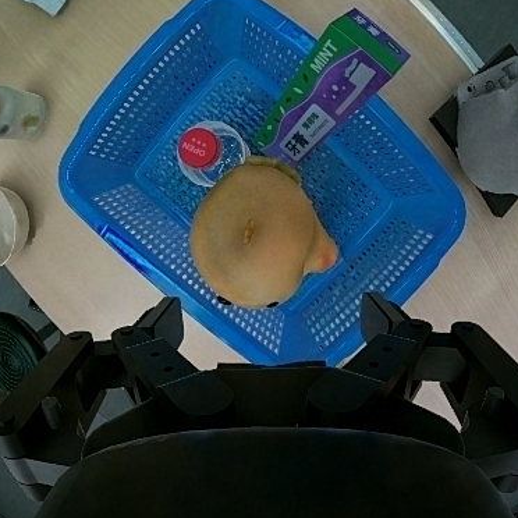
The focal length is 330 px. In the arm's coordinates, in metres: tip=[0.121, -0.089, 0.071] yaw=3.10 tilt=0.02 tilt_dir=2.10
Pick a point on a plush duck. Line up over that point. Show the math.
Plush duck: pixel (259, 241)
Where the gripper would land: (270, 284)
Offset right in the picture ≈ -0.006 m
Offset up in the picture ≈ 0.028 m
Picture right, in the arm's axes = (cos(yaw), sin(yaw)) = (cos(3.10), sin(3.10)) = (-0.999, 0.042)
Picture up, in the arm's axes = (-sin(yaw), cos(yaw)) = (-0.042, -0.999)
Move = offset right × picture right + offset up × picture up = -0.006 × (-0.999, 0.042) + 0.028 × (-0.042, -0.999) = (0.005, -0.028) m
New position = tip + move = (0.121, -0.089) + (0.005, -0.028) = (0.126, -0.117) m
Length of the move = √(0.005² + (-0.028)²) = 0.028 m
Lined up before the move (within 0.02 m)? 0.028 ≥ 0.02, so no
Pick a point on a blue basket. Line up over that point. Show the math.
Blue basket: pixel (209, 6)
Where the gripper would land: (270, 284)
Offset right in the picture ≈ -0.051 m
Offset up in the picture ≈ 0.238 m
Picture right, in the arm's axes = (cos(yaw), sin(yaw)) = (cos(3.10), sin(3.10)) = (-0.999, 0.042)
Picture up, in the arm's axes = (-sin(yaw), cos(yaw)) = (-0.042, -0.999)
Move = offset right × picture right + offset up × picture up = -0.051 × (-0.999, 0.042) + 0.238 × (-0.042, -0.999) = (0.041, -0.240) m
New position = tip + move = (0.121, -0.089) + (0.041, -0.240) = (0.162, -0.329) m
Length of the move = √(0.041² + (-0.240)²) = 0.243 m
Lined up before the move (within 0.02 m)? 0.243 ≥ 0.02, so no
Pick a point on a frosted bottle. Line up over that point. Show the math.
Frosted bottle: pixel (14, 114)
Where the gripper would land: (270, 284)
Offset right in the picture ≈ -0.306 m
Offset up in the picture ≈ 0.171 m
Picture right, in the arm's axes = (cos(yaw), sin(yaw)) = (cos(3.10), sin(3.10)) = (-0.999, 0.042)
Picture up, in the arm's axes = (-sin(yaw), cos(yaw)) = (-0.042, -0.999)
Move = offset right × picture right + offset up × picture up = -0.306 × (-0.999, 0.042) + 0.171 × (-0.042, -0.999) = (0.299, -0.184) m
New position = tip + move = (0.121, -0.089) + (0.299, -0.184) = (0.420, -0.273) m
Length of the move = √(0.299² + (-0.184)²) = 0.351 m
Lined up before the move (within 0.02 m)? 0.351 ≥ 0.02, so no
